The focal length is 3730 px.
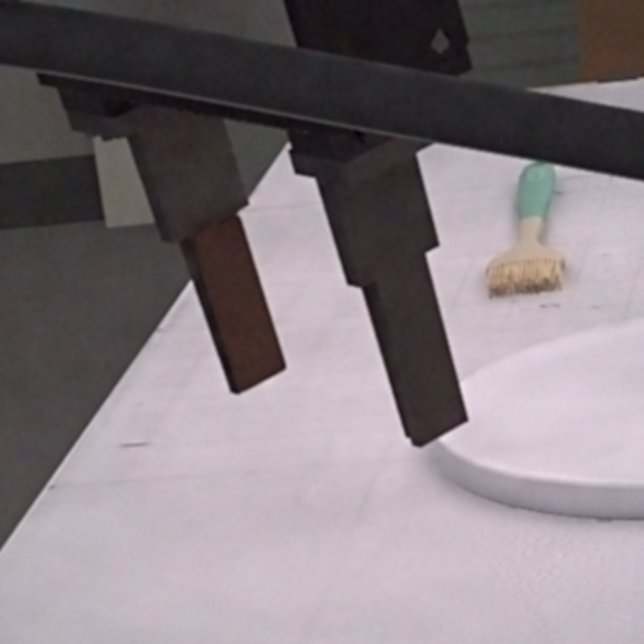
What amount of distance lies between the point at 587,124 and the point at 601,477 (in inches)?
33.44

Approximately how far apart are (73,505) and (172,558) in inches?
3.14

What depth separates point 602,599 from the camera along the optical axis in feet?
3.656

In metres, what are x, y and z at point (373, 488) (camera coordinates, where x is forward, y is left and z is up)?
(1.250, -0.017, -0.056)

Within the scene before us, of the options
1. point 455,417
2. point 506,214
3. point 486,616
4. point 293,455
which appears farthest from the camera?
point 506,214

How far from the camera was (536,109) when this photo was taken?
35.3 centimetres

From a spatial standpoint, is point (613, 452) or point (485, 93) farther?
point (613, 452)

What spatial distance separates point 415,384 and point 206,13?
0.109 metres

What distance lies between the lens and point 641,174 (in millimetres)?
353

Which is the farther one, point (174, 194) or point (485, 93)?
point (174, 194)

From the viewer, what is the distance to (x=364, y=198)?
3.001 ft

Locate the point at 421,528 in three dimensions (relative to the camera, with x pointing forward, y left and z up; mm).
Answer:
(1202, -32, -67)

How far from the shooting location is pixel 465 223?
1590mm

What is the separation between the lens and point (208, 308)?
1001mm

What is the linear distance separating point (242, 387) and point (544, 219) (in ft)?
1.874

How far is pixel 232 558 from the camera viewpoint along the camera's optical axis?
3.933ft

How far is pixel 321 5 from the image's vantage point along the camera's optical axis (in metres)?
0.871
